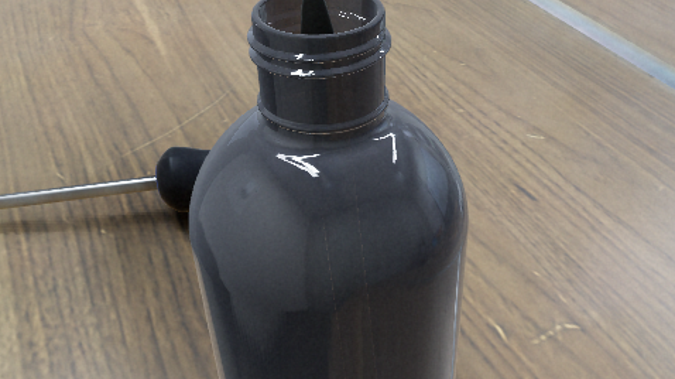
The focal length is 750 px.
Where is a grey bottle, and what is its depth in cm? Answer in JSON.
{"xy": [307, 359], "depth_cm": 15.4}
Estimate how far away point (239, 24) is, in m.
0.47
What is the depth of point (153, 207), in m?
0.32
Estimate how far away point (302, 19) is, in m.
0.14
